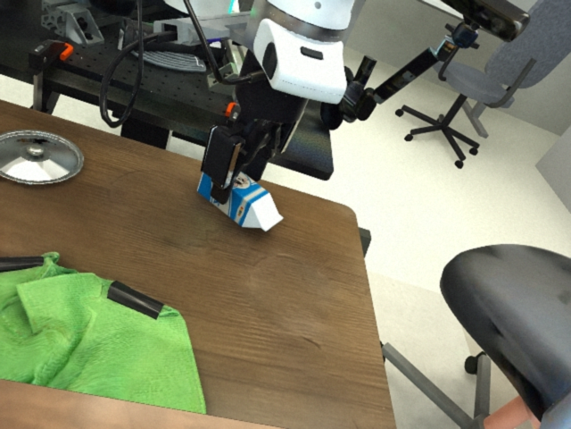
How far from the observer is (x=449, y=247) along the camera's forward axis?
2.063 m

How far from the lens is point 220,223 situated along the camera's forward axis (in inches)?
20.46

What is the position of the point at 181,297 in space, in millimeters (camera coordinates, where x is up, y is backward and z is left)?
(-80, -424, 101)

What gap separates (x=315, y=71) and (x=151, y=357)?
27.0 cm

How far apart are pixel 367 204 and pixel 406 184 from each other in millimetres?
422

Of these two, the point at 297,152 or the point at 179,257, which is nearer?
the point at 179,257

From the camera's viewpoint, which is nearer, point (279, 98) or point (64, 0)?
point (279, 98)

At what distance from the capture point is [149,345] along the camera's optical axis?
366 millimetres

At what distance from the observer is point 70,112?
5.809 feet

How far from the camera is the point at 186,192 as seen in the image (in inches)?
21.21

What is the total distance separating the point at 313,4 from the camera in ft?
1.178

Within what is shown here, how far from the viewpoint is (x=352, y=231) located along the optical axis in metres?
0.604

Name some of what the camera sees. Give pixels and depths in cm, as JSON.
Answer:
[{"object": "steel pot lid", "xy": [36, 155], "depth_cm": 48.0}]

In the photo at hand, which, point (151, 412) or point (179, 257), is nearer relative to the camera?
point (151, 412)

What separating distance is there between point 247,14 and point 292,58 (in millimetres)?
140

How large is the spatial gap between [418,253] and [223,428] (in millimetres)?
1820

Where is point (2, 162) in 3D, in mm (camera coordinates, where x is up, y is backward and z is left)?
(55, -461, 299)

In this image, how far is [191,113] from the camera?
2.192 ft
